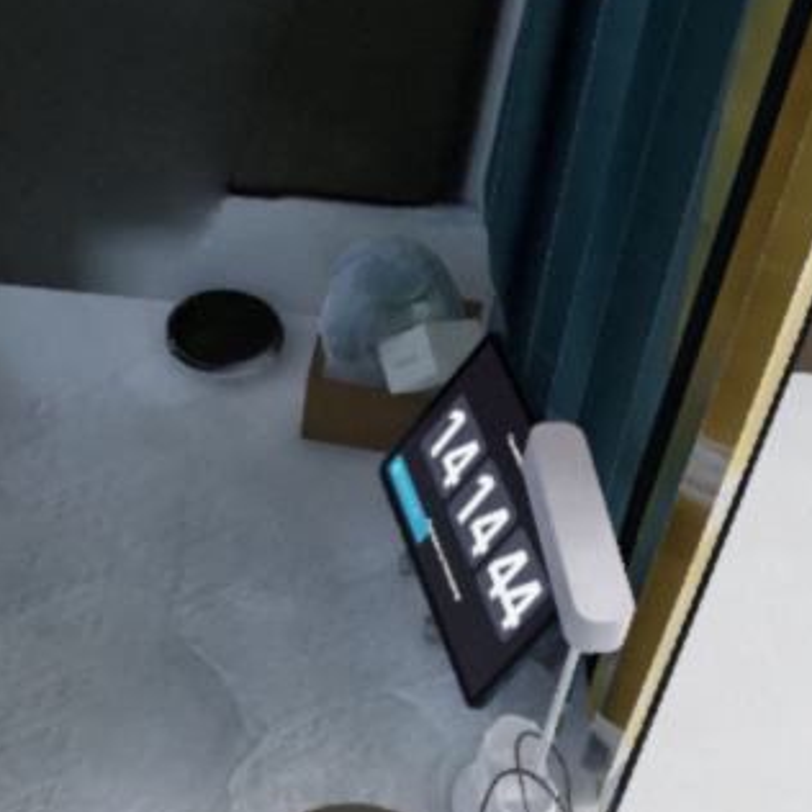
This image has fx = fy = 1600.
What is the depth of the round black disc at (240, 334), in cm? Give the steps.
True span ≈ 10.2 cm
Edges: (167, 334), (285, 334)
Span in pixels = 285 - 167 = 118 px
Depth = focal length * true span / span in pixels = 1600 * 10.2 / 118 = 138.3 cm
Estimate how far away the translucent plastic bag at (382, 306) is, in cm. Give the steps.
True span ≈ 13.4 cm
Edges: (326, 359), (438, 254)
Span in pixels = sqrt((438 - 326)^2 + (359 - 254)^2) = 154 px
Depth = focal length * true span / span in pixels = 1600 * 13.4 / 154 = 139.2 cm
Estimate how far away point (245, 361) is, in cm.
140.4
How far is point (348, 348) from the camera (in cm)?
132.1
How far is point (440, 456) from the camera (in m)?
1.27
